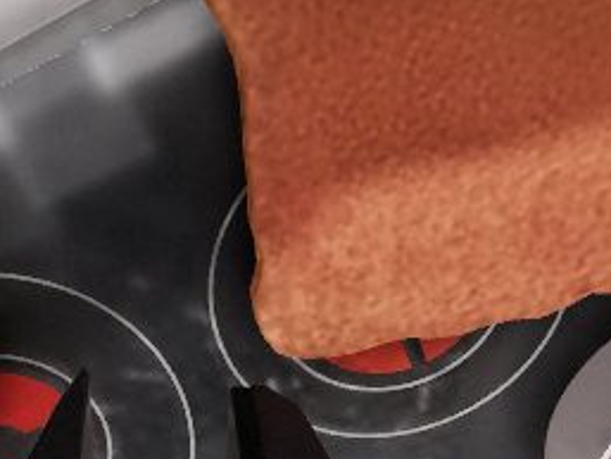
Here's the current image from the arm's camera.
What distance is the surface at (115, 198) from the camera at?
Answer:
The surface at (115, 198) sits about 154 millimetres away.
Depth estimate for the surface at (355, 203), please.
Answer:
It's 157 millimetres away.
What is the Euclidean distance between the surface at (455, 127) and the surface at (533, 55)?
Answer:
19 millimetres or so.
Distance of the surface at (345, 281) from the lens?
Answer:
Looks like 161 millimetres.
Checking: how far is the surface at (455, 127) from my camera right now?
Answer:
The surface at (455, 127) sits about 156 millimetres away.
